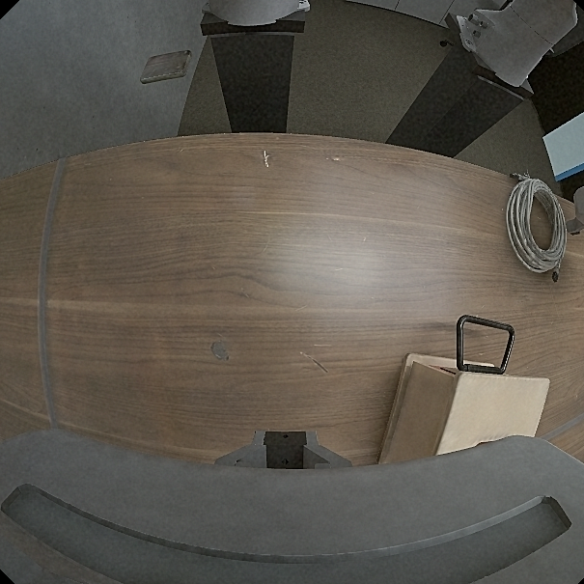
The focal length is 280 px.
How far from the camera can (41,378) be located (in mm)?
274

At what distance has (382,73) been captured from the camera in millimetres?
1258

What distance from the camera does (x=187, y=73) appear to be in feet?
3.640

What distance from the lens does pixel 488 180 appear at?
32.5 cm

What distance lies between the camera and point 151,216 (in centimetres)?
29.5

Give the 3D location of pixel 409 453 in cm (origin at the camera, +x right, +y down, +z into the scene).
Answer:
(12.5, 17.1, 24.3)

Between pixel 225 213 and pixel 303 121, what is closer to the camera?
pixel 225 213

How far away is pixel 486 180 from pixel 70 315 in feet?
2.019

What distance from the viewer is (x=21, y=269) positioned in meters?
0.279

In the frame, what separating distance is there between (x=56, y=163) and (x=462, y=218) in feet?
1.977

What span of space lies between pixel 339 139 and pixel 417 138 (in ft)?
1.606

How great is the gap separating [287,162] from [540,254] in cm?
39.9

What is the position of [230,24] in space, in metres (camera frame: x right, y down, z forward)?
(-0.102, -0.433, 0.295)

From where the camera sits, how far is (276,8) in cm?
27.2

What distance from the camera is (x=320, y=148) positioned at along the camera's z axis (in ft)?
1.017

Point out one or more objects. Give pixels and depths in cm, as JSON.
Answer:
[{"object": "white ethernet cable", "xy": [537, 260], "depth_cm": 30.2}, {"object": "wooden box", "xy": [432, 422], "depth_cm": 22.3}]

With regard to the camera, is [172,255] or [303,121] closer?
[172,255]

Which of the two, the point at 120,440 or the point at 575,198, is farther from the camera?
the point at 120,440
